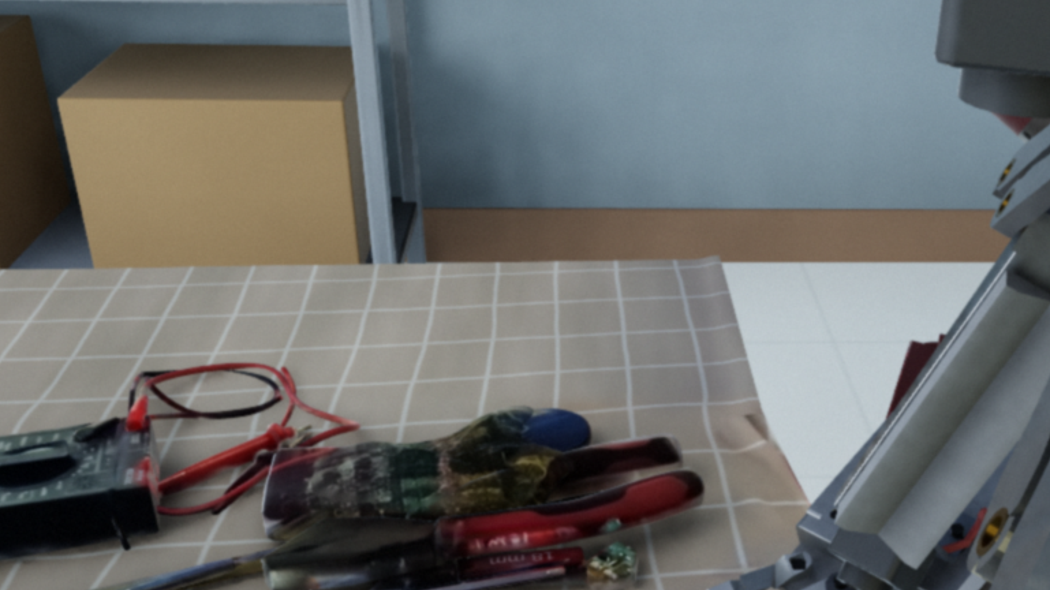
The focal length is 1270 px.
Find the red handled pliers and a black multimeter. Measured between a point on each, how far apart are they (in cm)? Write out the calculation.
Red handled pliers: pixel (370, 551), depth ≈ 56.2 cm
Black multimeter: pixel (108, 471), depth ≈ 60.7 cm
Difference in the image plane ≈ 14.0 cm
Depth difference = 60.7 - 56.2 = 4.5 cm
Total distance = √(difference in the image plane² + depth difference²) = √(14.0² + 4.5²) = 14.7 cm
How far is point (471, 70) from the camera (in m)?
2.10
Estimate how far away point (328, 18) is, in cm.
203.5
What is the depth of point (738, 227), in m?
2.26
